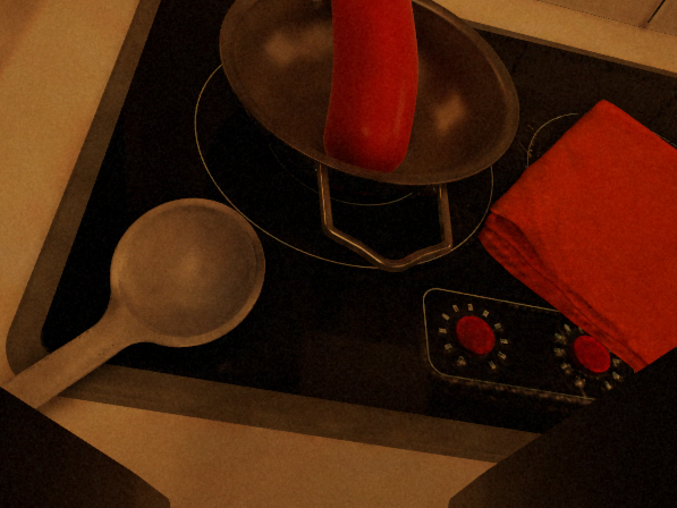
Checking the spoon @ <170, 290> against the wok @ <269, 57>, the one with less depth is the spoon.
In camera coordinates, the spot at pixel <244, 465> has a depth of 15.8 cm.
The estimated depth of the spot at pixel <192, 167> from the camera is 19.8 cm.
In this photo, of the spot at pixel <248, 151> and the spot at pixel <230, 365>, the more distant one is the spot at pixel <248, 151>.
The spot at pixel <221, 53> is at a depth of 18.6 cm.
